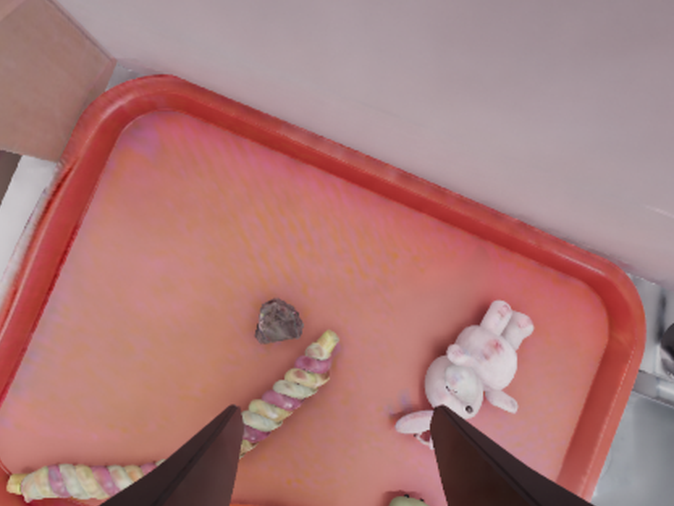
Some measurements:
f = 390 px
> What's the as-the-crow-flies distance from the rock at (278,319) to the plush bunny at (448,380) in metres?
I get 0.111m.
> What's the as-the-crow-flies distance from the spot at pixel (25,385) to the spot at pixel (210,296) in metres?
I get 0.129m.
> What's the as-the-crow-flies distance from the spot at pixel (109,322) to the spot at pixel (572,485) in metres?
I get 0.336m.
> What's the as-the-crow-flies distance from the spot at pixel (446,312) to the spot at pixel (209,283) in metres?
I get 0.166m.
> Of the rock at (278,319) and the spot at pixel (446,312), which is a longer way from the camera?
It would be the spot at pixel (446,312).
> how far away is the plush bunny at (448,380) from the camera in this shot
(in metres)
Close to 0.247m.
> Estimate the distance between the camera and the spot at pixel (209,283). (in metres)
It's roughly 0.261m from the lens.
